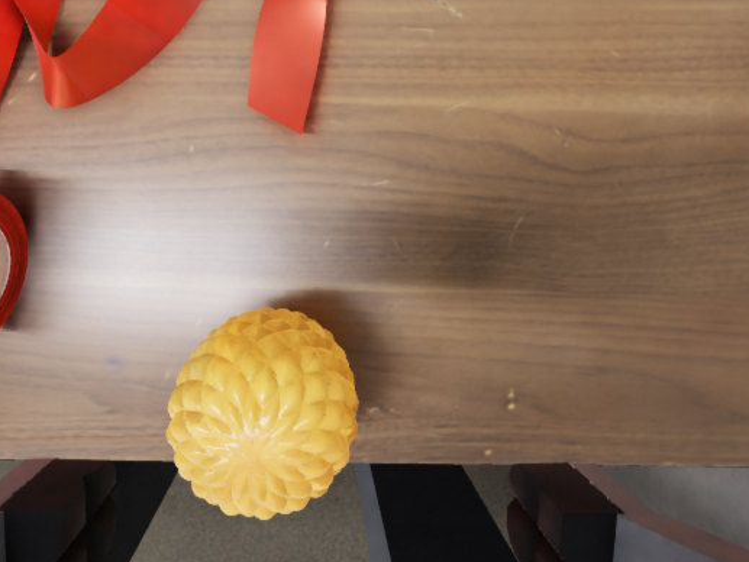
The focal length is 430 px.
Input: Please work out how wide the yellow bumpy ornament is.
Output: approx. 7.8 cm
